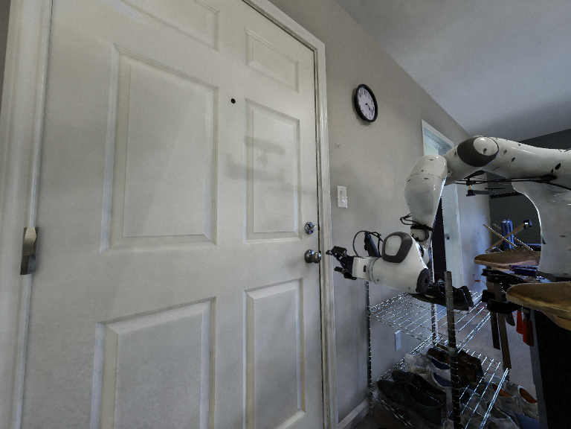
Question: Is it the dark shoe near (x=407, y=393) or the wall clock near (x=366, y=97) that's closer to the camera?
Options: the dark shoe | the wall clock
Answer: the dark shoe

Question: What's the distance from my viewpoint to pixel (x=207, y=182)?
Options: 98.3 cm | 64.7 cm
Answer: 64.7 cm

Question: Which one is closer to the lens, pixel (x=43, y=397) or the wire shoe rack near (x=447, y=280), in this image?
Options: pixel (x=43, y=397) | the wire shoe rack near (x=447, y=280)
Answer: pixel (x=43, y=397)

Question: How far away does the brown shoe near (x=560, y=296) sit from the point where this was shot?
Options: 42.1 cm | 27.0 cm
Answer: 42.1 cm

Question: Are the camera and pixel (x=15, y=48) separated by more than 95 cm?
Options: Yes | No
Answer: No

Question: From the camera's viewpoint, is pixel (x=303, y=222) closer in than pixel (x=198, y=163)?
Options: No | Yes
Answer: No

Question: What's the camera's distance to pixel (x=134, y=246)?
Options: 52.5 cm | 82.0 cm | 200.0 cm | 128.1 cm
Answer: 52.5 cm

